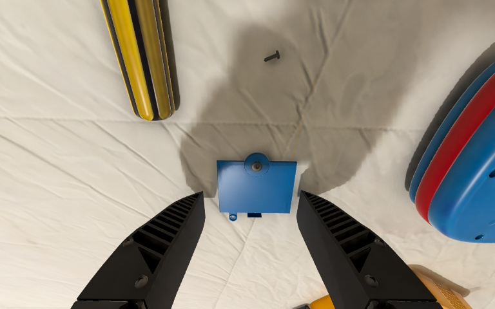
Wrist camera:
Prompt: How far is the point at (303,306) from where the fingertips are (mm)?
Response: 245 mm

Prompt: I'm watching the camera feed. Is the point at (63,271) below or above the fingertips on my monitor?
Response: Below

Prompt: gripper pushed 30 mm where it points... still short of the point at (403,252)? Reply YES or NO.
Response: NO

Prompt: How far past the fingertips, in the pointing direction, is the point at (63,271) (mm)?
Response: 26 mm

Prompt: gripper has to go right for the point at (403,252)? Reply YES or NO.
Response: YES

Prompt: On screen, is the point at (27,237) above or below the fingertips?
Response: Below

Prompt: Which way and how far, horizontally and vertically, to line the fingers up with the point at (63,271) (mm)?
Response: Left 227 mm and down 127 mm

